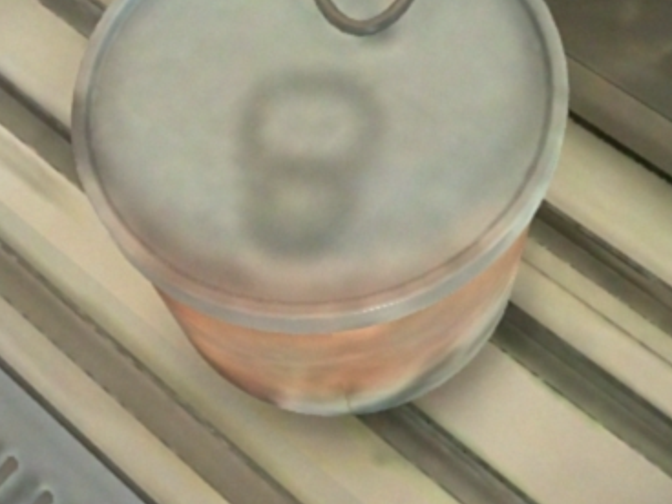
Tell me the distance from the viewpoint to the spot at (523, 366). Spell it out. twenty-four centimetres
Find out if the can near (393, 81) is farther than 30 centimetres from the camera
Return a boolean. false
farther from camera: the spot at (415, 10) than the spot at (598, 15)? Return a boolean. false
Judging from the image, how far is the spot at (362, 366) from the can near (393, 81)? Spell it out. five centimetres
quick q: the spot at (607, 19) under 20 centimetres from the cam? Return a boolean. false
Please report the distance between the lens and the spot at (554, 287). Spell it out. twenty-five centimetres
